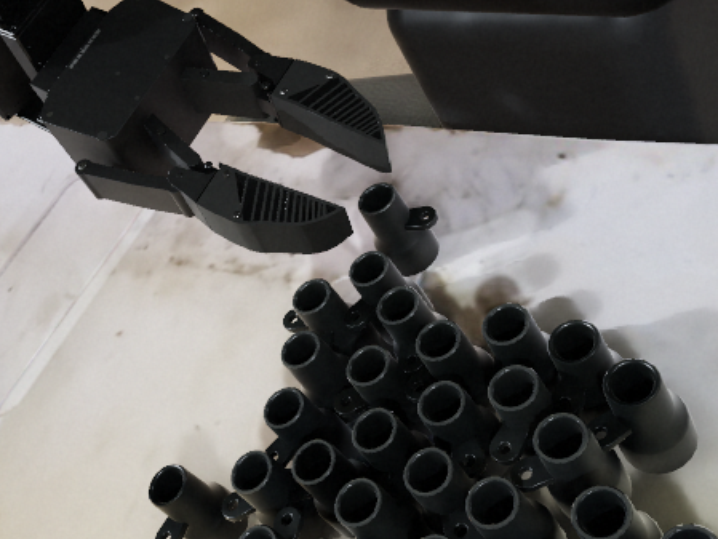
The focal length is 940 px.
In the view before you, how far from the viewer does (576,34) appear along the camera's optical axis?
0.495 metres

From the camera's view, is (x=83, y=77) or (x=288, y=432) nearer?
(x=288, y=432)

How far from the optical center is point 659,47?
49.3 centimetres

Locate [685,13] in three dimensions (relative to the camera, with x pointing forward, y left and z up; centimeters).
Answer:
(49.9, -16.9, 13.3)

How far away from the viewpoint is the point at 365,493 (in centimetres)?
33.5

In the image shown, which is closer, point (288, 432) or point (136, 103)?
point (288, 432)

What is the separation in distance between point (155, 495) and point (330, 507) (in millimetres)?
72

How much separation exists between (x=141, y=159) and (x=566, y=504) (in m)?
0.244

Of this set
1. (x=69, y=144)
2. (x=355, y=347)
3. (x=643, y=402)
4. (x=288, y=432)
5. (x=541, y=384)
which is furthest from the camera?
(x=69, y=144)

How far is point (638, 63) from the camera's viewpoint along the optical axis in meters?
0.496

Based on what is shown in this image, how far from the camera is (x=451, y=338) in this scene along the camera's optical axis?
36.2cm

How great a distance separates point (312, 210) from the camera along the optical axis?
393 millimetres

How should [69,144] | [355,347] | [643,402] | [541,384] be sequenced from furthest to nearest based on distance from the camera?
[69,144]
[355,347]
[541,384]
[643,402]

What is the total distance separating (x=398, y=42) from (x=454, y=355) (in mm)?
291

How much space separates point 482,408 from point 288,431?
74 millimetres

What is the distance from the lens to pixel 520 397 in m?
0.341

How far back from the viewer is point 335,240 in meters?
0.409

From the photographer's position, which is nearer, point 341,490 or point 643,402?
point 643,402

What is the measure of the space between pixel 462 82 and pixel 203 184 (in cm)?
22.8

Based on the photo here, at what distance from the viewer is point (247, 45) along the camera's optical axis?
443 millimetres

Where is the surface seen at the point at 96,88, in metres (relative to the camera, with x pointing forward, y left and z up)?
(0.425, 0.120, 0.083)

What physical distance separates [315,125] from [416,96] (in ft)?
3.134

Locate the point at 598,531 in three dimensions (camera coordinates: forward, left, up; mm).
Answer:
(306, -77, -84)
